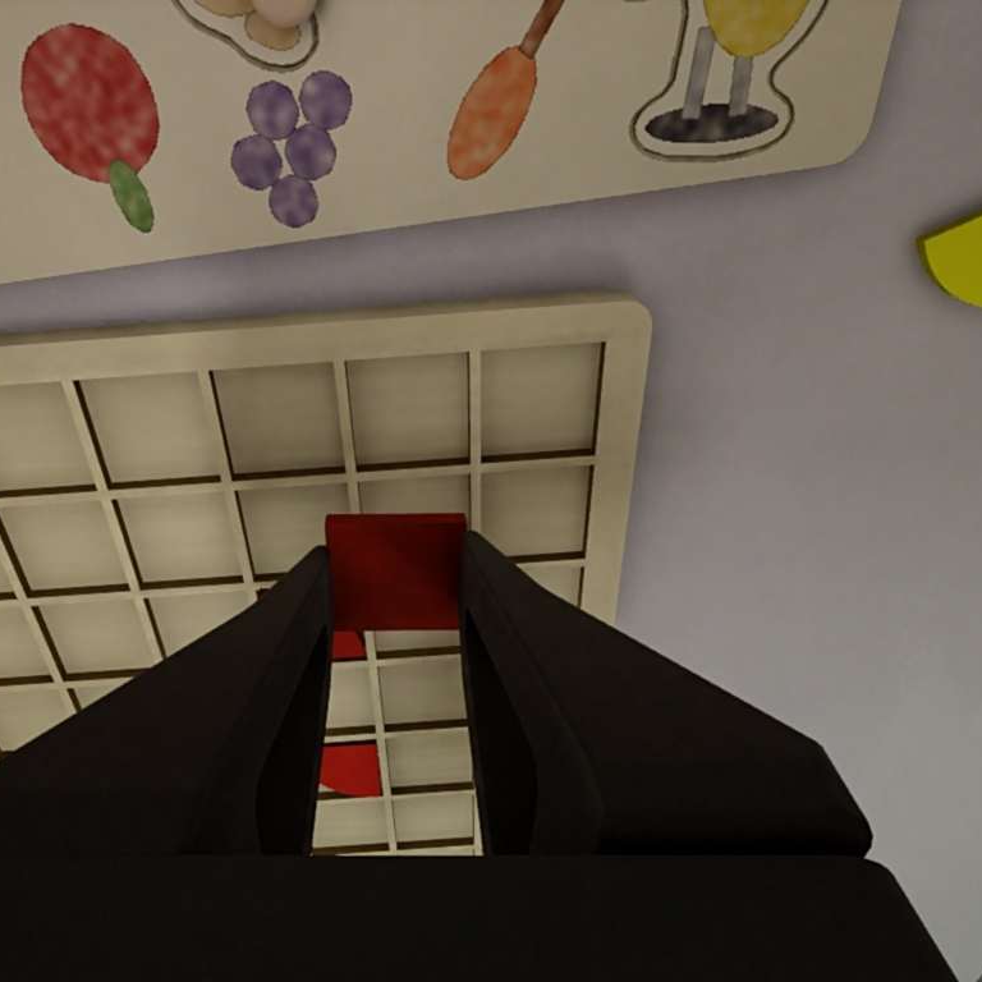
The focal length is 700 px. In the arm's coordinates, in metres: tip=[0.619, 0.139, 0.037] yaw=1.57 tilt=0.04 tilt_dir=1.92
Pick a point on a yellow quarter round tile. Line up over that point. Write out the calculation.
Yellow quarter round tile: pixel (980, 247)
Going straight down, the gripper lands at: (390, 475)
Error right in the image ≈ 0.120 m
Error up in the image ≈ 0.048 m
Image right, in the arm's axes = (cos(yaw), sin(yaw)) = (cos(1.57), sin(1.57)) = (0.001, 1.000)
Image up, in the arm's axes = (-sin(yaw), cos(yaw)) = (-1.000, 0.001)
Move = error right × image right + error up × image up = 0.120 × (0.001, 1.000) + 0.048 × (-1.000, 0.001) = (-0.048, 0.120) m
Goal = tip + move = (0.619, 0.139) + (-0.048, 0.120) = (0.571, 0.259) m
Length of the move = √((-0.048)² + 0.120²) = 0.129 m
Lined up before the move (within 0.02 m)? 0.129 ≥ 0.02, so no
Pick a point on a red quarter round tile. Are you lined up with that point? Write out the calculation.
Red quarter round tile: pixel (358, 769)
Going straight down, the gripper lands at: (390, 475)
Error right in the image ≈ -0.010 m
Error up in the image ≈ -0.100 m
Image right, in the arm's axes = (cos(yaw), sin(yaw)) = (cos(1.57), sin(1.57)) = (0.001, 1.000)
Image up, in the arm's axes = (-sin(yaw), cos(yaw)) = (-1.000, 0.001)
Move = error right × image right + error up × image up = -0.010 × (0.001, 1.000) + (-0.100) × (-1.000, 0.001) = (0.100, -0.010) m
Goal = tip + move = (0.619, 0.139) + (0.100, -0.010) = (0.719, 0.129) m
Length of the move = √(0.100² + (-0.010)²) = 0.100 m
Lined up (within 0.02 m)? 0.100 ≥ 0.02, so no
